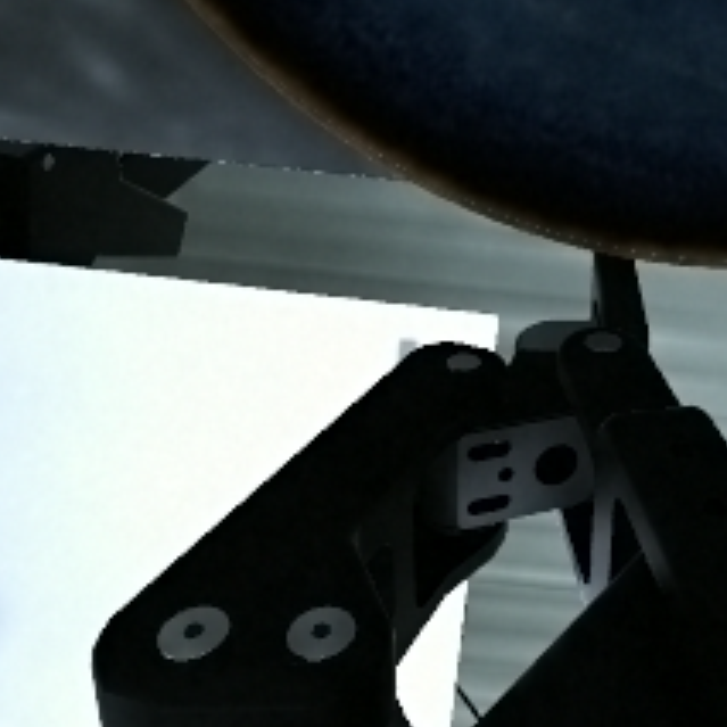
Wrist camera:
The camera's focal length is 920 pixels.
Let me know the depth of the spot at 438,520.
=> 12.5 cm
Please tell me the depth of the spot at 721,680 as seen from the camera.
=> 7.0 cm
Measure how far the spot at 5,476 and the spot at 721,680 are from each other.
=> 32.3 cm
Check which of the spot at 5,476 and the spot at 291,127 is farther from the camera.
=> the spot at 5,476
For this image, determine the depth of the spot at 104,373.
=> 33.1 cm
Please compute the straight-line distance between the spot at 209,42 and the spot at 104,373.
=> 18.1 cm
